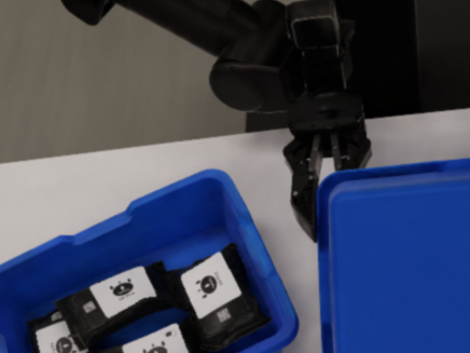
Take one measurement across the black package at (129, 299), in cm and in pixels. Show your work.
Real span ≈ 12.9 cm
Opposite edges: (67, 325), (171, 282)
Apparent span = √((171 − 67)² + (325 − 282)²) = 113 px
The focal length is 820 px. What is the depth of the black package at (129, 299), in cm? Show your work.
Distance from the camera = focal length × real span / apparent span = 820 × 12.9 / 113 = 93.6 cm
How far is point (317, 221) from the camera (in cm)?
82.3
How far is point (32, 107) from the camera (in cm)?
227.0
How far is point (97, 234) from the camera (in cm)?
94.5
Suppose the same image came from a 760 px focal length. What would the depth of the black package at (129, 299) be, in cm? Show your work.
Distance from the camera = focal length × real span / apparent span = 760 × 12.9 / 113 = 86.8 cm
